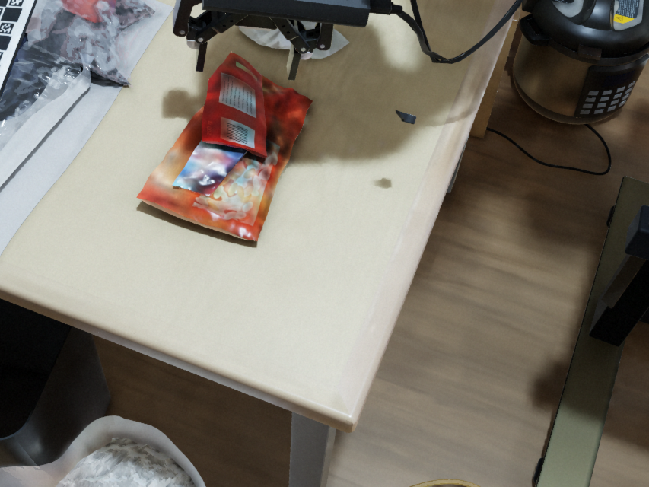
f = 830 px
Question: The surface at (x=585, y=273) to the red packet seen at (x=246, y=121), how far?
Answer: 1.057 m

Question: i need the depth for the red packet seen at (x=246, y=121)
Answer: 0.862 m

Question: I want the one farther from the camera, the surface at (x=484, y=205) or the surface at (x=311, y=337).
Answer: the surface at (x=484, y=205)

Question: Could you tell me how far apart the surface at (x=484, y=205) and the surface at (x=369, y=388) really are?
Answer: 1.093 m

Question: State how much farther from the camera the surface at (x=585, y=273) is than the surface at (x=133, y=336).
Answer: 0.932 m

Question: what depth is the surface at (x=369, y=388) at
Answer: 0.760 m

